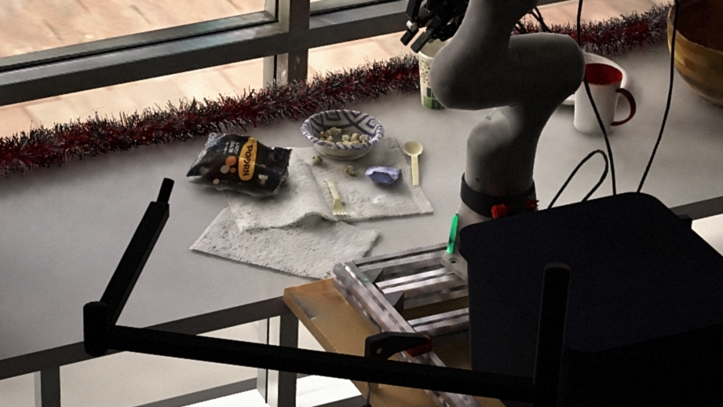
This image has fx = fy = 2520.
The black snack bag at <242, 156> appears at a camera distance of 14.7 feet.
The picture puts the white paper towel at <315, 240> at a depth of 14.2 feet.
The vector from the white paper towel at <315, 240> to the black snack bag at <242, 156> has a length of 0.8 feet.
